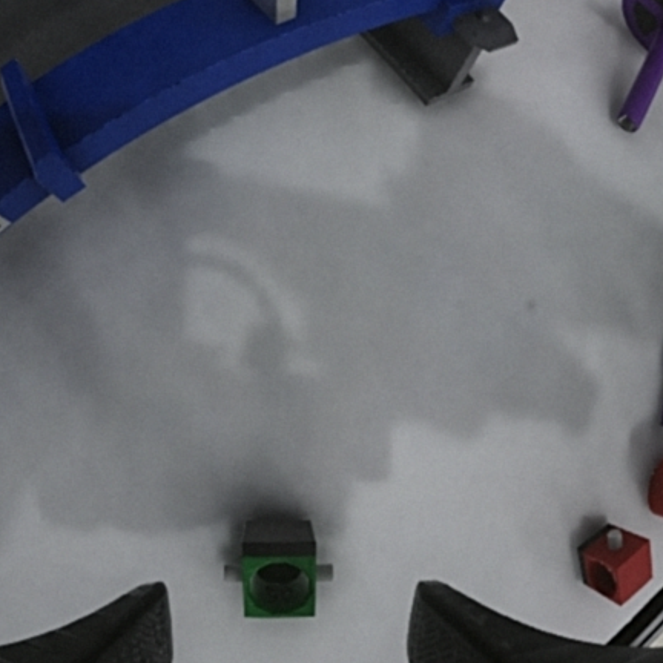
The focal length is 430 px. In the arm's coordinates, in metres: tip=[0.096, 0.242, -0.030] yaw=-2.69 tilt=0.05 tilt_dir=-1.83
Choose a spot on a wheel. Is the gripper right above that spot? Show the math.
Wheel: pixel (656, 22)
Where the gripper would land: (285, 543)
Offset right in the image ≈ 0.228 m
Offset up in the image ≈ 0.259 m
Image right, in the arm's axes = (cos(yaw), sin(yaw)) = (cos(-2.69), sin(-2.69)) = (-0.900, -0.436)
Image up, in the arm's axes = (-sin(yaw), cos(yaw)) = (0.436, -0.900)
Move = offset right · image right + offset up · image up = 0.228 · (-0.900, -0.436) + 0.259 · (0.436, -0.900) = (-0.092, -0.333) m
Goal = tip + move = (0.096, 0.242) + (-0.092, -0.333) = (0.004, -0.091) m
Distance to move = √((-0.092)² + (-0.333)²) = 0.345 m
Lined up (within 0.02 m)? 0.345 ≥ 0.02, so no
